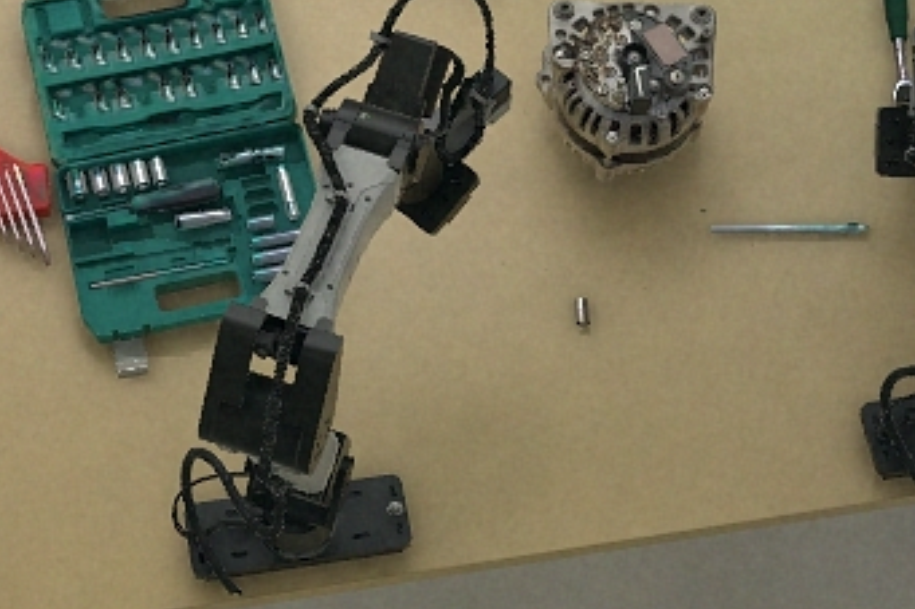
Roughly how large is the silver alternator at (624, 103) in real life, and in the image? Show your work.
Actual size ≈ 16.1 cm
Endpoints: (623, 171), (627, 3)
Size in pixels = √((627 - 623)² + (171 - 3)²) = 168 px
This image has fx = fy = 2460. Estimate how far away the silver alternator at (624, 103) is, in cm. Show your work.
Depth = focal length × actual size / size in pixels = 2460 × 16.1 / 168 = 235.8 cm
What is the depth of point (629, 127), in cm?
227.3
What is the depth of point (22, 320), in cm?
236.8
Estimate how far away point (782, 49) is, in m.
2.445
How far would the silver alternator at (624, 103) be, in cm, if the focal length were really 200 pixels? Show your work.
Depth = focal length × actual size / size in pixels = 200 × 16.1 / 168 = 19.2 cm
